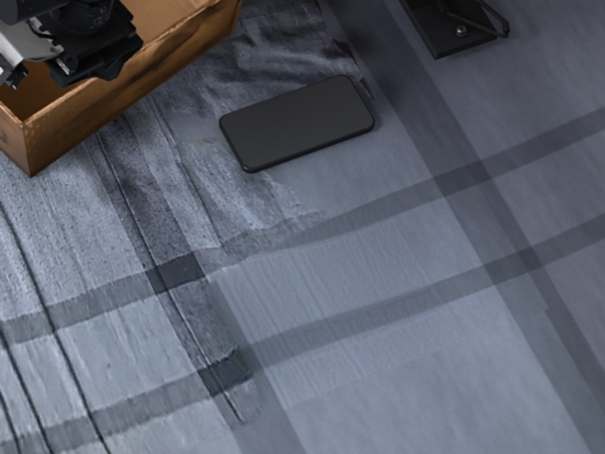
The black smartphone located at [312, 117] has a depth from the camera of 2.55 m.
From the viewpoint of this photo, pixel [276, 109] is 2.55 m away.
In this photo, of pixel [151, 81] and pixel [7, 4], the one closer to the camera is pixel [7, 4].
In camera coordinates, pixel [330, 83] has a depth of 2.57 m.
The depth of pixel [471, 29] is 2.60 m.
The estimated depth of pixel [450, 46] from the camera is 2.59 m.
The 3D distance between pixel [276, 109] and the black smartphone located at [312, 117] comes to 0.04 m.
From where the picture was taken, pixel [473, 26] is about 2.61 m away.
